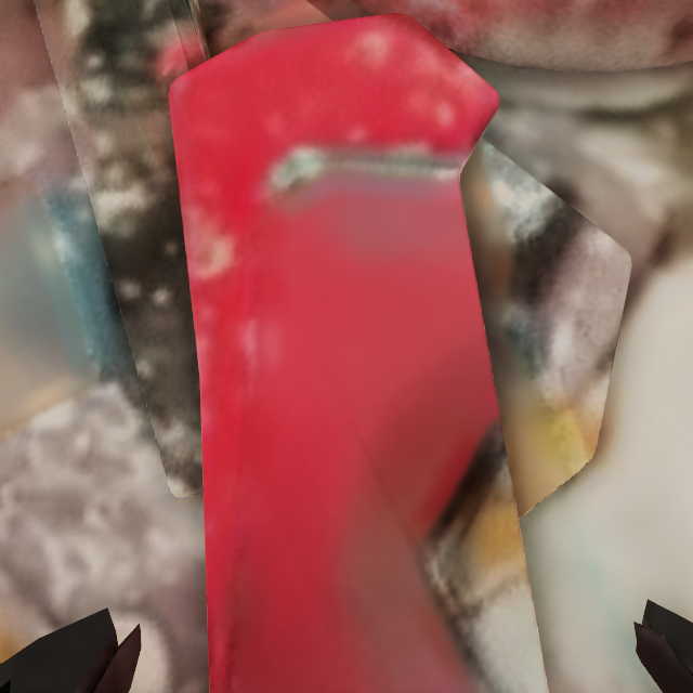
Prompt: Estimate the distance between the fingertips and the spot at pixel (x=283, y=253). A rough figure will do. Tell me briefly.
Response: 6 cm.

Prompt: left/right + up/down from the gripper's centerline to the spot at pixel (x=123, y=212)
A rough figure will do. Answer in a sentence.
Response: Shift it 4 cm left and 5 cm up.

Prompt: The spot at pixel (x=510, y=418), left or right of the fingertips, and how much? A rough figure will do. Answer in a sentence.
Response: It's 2 cm right.

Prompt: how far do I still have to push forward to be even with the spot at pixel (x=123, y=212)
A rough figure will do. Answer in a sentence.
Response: The spot at pixel (x=123, y=212) is 5 cm ahead.

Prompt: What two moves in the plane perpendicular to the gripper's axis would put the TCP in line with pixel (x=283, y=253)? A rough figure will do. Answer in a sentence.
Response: Shift 2 cm left and 4 cm up.

